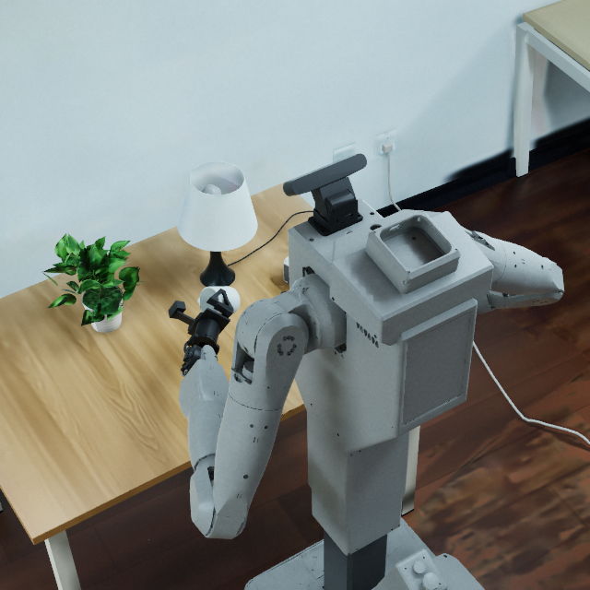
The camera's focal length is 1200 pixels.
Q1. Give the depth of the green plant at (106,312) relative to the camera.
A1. 3.07 m

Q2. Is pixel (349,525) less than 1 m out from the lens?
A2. nope

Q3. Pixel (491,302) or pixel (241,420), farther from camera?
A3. pixel (491,302)

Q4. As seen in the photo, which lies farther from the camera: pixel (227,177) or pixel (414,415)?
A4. pixel (227,177)

